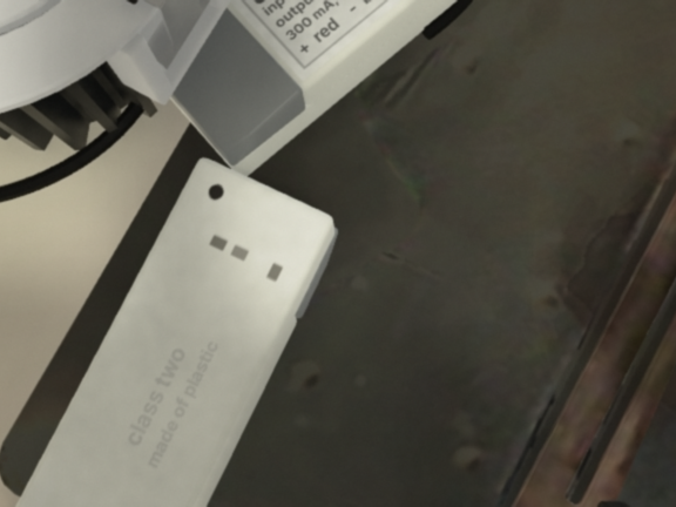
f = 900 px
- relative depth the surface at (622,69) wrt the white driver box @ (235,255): 29 mm.
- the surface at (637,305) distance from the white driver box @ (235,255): 85 mm.
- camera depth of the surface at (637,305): 189 mm.
